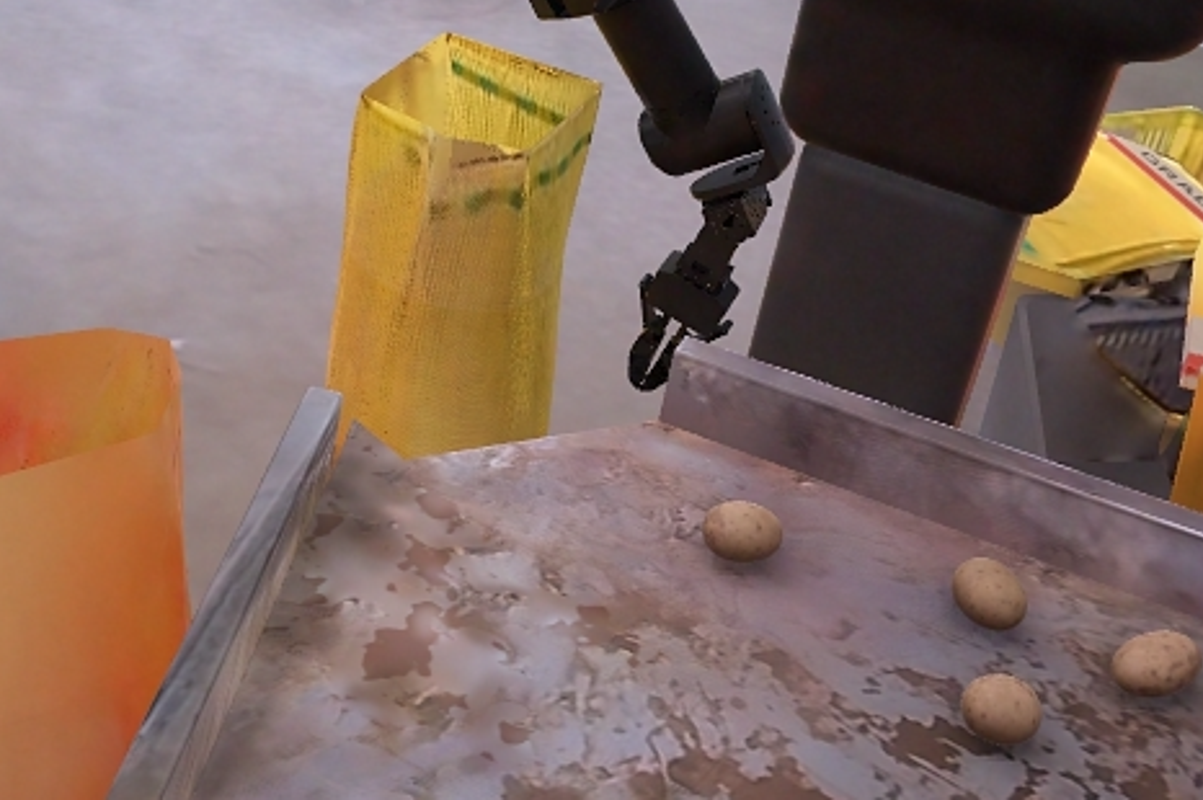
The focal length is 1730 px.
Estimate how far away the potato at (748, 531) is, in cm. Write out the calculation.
True span ≈ 4.8 cm
Opposite edges: (702, 531), (781, 531)
Span in pixels = 781 - 702 = 79 px
Depth = focal length * true span / span in pixels = 1730 * 4.8 / 79 = 105.1 cm
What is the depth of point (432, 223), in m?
1.656
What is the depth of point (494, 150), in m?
1.607
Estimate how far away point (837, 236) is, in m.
1.378
